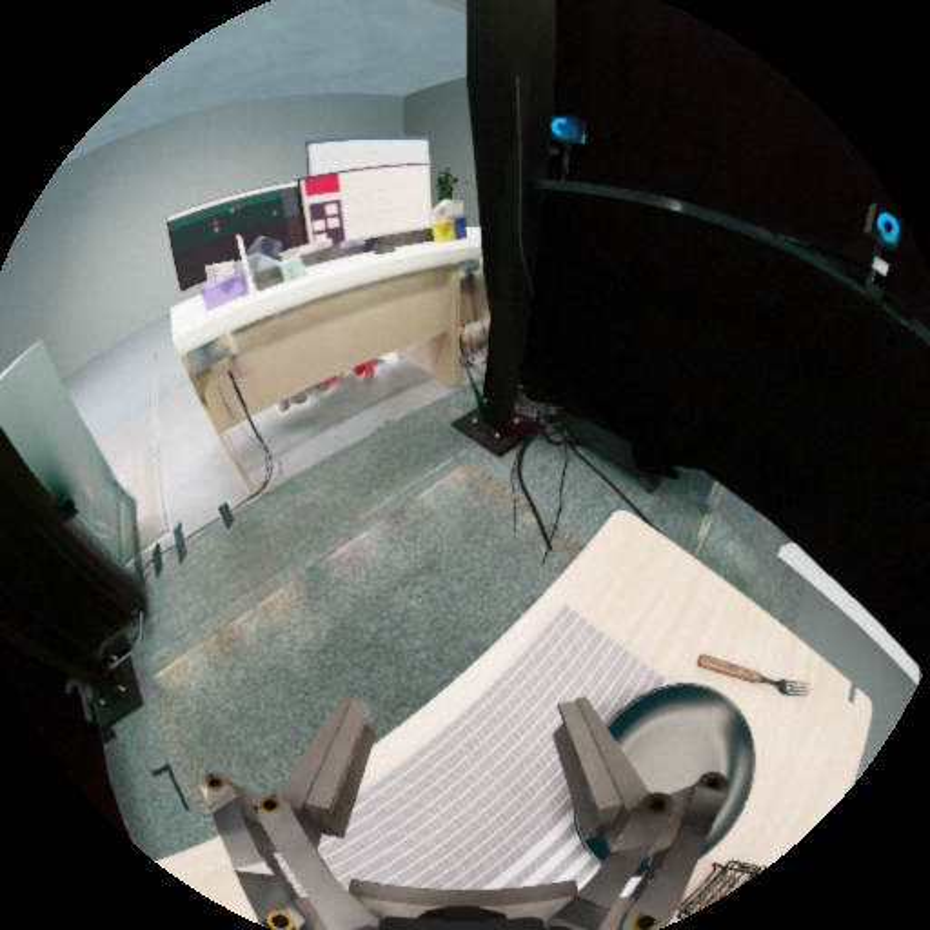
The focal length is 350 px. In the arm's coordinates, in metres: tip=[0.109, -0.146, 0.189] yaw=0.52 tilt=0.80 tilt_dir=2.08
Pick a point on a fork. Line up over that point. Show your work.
Fork: at (720, 667)
Going straight down, the gripper lands at: (461, 721)
Error right in the picture ≈ 0.290 m
Error up in the picture ≈ 0.012 m
Picture right, in the arm's axes = (cos(yaw), sin(yaw)) = (cos(0.52), sin(0.52)) = (0.868, 0.497)
Picture up, in the arm's axes = (-sin(yaw), cos(yaw)) = (-0.497, 0.868)
Move = error right × picture right + error up × picture up = 0.290 × (0.868, 0.497) + 0.012 × (-0.497, 0.868) = (0.246, 0.155) m
Goal = tip + move = (0.109, -0.146) + (0.246, 0.155) = (0.355, 0.009) m
Distance to move = √(0.246² + 0.155²) = 0.291 m
Lined up before moving (within 0.02 m)? 0.291 ≥ 0.02, so no
